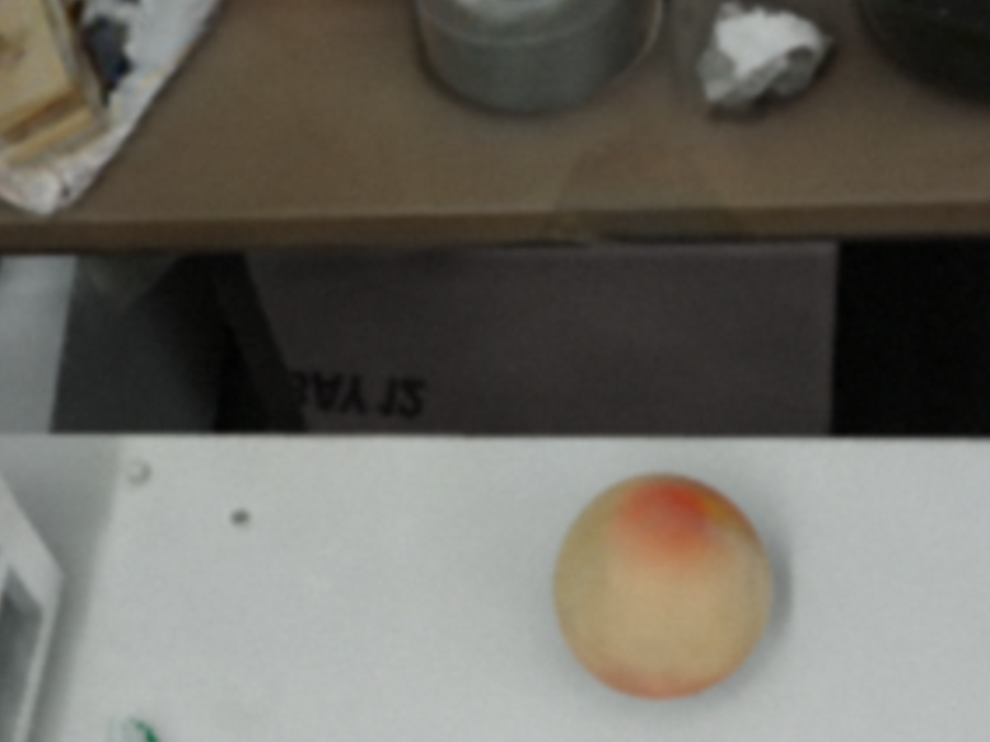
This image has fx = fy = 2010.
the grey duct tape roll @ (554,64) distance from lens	928 mm.
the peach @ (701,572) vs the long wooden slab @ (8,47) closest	The peach.
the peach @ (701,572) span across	78 mm.
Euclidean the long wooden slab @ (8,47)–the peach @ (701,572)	500 mm.
